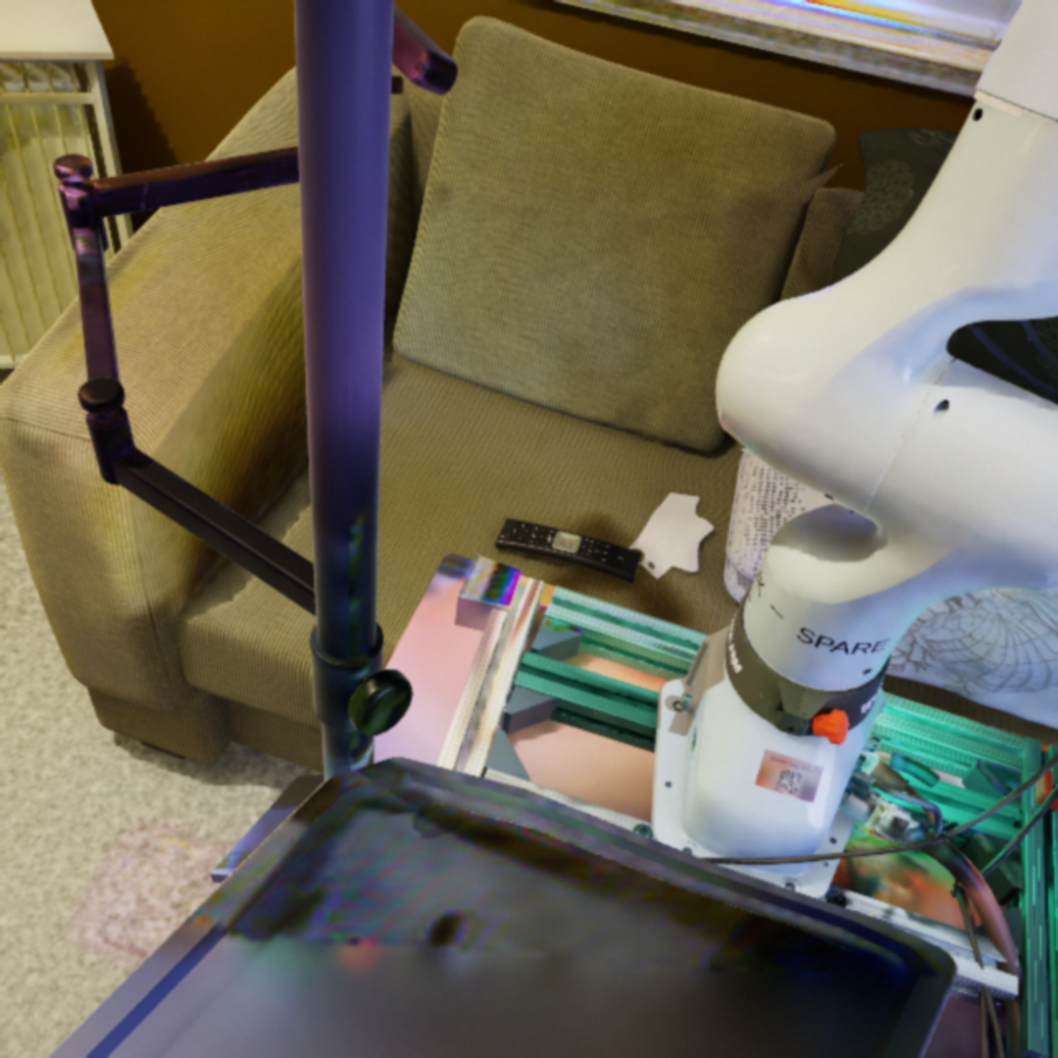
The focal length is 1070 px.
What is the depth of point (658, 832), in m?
0.827
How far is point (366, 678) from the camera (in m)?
0.627
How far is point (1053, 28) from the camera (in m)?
0.527
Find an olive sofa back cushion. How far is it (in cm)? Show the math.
Position in the image: (667, 202)
Opposite edges: (426, 185), (779, 294)
Apparent size = √((779 - 426)² + (294 - 185)²) = 369 px
Real size ≈ 54.9 cm
Distance from the camera = focal length · real size / apparent size = 1070 · 54.9 / 369 = 159.2 cm
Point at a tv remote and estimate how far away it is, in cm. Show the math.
Position in the image: (584, 546)
Opposite edges: (501, 531), (637, 566)
Apparent size = √((637 - 501)² + (566 - 531)²) = 140 px
Real size ≈ 19.3 cm
Distance from the camera = focal length · real size / apparent size = 1070 · 19.3 / 140 = 147.5 cm
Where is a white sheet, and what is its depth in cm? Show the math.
Position in the image: (667, 539)
Opposite edges: (649, 518), (697, 551)
Apparent size = √((697 - 649)² + (551 - 518)²) = 58 px
Real size ≈ 8.7 cm
Distance from the camera = focal length · real size / apparent size = 1070 · 8.7 / 58 = 160.5 cm
